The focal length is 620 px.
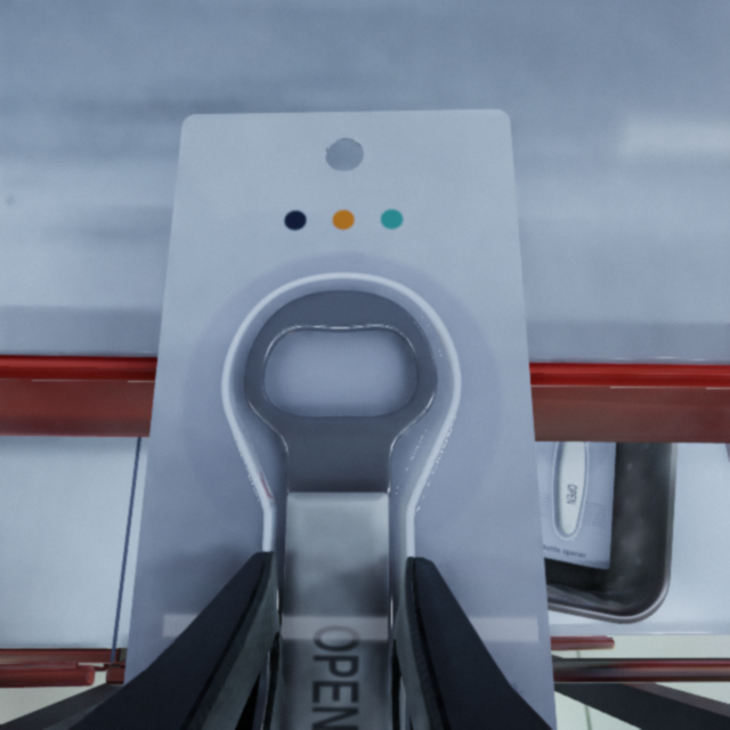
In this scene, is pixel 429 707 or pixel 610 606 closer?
pixel 429 707

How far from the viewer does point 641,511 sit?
18.20 inches

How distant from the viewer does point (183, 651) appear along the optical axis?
0.069 m

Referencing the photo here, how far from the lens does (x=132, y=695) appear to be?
0.061 m

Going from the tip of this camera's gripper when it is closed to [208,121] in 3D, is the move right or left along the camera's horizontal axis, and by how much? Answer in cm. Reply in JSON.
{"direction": "left", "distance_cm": 3.0}

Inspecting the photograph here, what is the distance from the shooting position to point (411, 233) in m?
0.127

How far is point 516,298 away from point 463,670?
74mm

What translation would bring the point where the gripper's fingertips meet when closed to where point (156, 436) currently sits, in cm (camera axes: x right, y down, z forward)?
(-3.5, -2.3, 1.6)

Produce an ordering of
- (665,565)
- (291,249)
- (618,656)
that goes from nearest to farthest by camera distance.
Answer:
(291,249)
(665,565)
(618,656)

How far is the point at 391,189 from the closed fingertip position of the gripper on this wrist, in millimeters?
80

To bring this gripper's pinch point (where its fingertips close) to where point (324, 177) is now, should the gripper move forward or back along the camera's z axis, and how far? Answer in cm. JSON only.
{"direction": "forward", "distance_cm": 3.1}

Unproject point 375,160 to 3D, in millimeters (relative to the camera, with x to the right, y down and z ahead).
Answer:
(2, -44, 132)

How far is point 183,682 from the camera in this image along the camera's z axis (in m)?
0.063

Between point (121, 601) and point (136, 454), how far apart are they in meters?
0.111

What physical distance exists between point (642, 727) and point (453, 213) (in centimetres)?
77.5

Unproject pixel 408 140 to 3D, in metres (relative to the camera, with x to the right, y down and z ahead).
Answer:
(0.009, -0.048, 0.133)

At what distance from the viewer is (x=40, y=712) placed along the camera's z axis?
1.788 feet

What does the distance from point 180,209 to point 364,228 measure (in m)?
0.039

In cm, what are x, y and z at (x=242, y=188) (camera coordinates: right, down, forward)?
(-2.6, -3.7, 13.1)

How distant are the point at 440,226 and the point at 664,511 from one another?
1.298ft

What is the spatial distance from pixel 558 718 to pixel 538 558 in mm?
1208

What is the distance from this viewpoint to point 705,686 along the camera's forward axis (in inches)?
44.74

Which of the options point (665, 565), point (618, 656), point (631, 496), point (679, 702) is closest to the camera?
point (665, 565)

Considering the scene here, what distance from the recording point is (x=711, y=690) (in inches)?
44.65

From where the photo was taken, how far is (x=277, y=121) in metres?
0.136

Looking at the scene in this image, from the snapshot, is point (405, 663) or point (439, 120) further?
point (439, 120)

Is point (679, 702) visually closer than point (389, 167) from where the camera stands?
No
